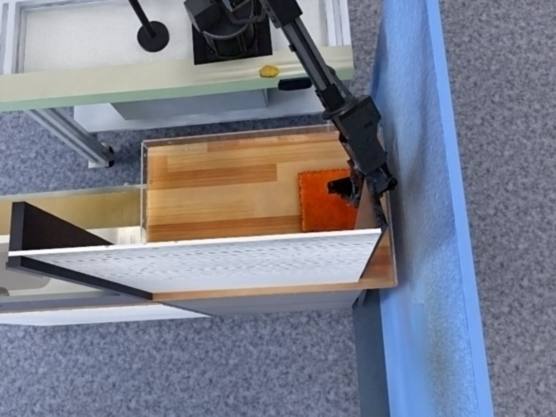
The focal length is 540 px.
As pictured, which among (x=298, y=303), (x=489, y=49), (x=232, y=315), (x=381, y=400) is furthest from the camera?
(x=489, y=49)

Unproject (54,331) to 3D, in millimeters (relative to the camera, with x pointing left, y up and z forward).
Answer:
(579, -320, 1412)

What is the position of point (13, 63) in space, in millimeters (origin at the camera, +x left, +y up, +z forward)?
(489, 268, 1007)

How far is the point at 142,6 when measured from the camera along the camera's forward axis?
3.454 feet

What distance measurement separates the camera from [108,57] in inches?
40.64

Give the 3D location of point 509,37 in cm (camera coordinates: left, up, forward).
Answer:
(-63.6, 47.1, 149.9)

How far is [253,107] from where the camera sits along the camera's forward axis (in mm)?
1292

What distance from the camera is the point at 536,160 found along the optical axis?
1.411m

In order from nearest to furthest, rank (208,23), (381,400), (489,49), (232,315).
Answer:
(208,23)
(381,400)
(232,315)
(489,49)

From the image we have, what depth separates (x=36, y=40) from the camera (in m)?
1.055

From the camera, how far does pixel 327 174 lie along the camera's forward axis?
88.6 cm

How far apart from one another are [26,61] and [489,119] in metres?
1.119

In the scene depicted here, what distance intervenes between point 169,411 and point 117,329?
0.244 metres

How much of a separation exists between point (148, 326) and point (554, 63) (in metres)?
1.284

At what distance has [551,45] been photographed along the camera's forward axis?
4.864 feet

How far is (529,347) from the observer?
4.278ft

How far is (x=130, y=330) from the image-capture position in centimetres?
139.6

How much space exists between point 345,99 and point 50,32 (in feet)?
2.245

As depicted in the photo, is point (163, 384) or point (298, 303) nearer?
point (298, 303)

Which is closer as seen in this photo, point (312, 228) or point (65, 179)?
point (312, 228)

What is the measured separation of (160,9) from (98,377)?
90.2cm

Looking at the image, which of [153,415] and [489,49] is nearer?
[153,415]

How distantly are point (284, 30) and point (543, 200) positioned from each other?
3.352 feet
